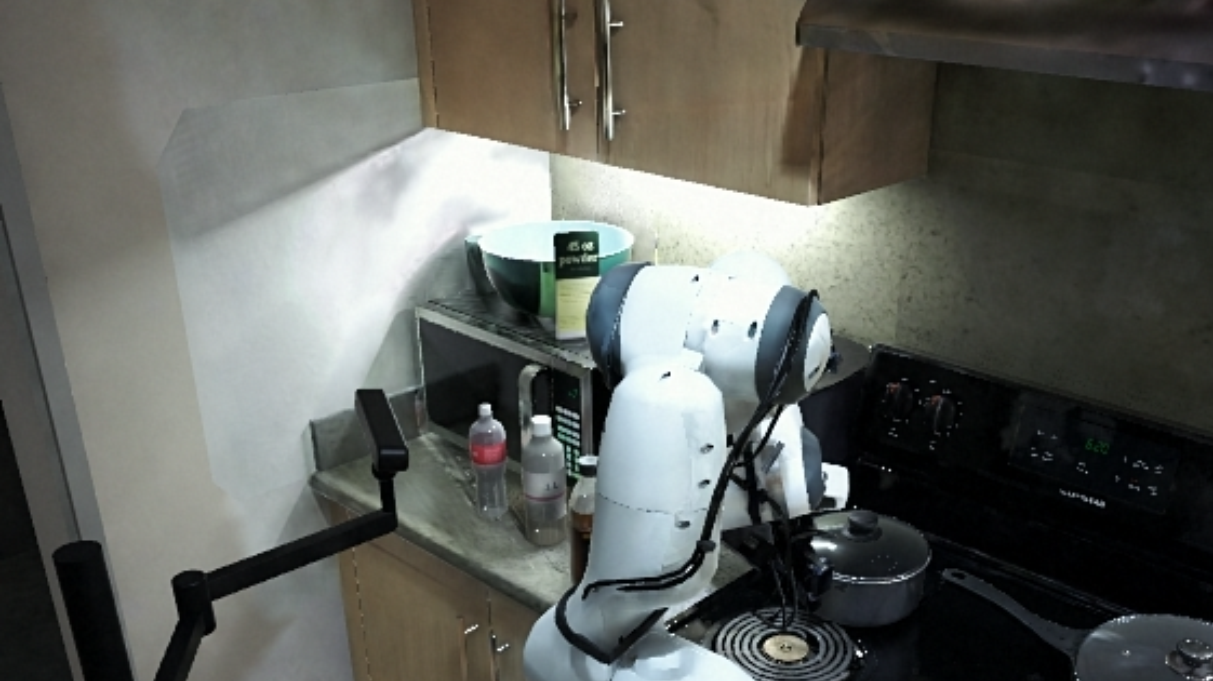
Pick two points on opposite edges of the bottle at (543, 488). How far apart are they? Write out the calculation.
Real size ~ 22.1 cm
Edges: (543, 415), (543, 546)
Size in the image = 546 - 415 = 131 px
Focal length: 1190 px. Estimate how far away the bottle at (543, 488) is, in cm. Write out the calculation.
Distance = focal length * real size / size in the image = 1190 * 22.1 / 131 = 200.8 cm
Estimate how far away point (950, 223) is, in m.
1.823
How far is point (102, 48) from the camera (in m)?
1.706
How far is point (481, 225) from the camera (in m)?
2.310
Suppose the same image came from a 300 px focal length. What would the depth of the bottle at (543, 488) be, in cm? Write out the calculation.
Distance = focal length * real size / size in the image = 300 * 22.1 / 131 = 50.6 cm
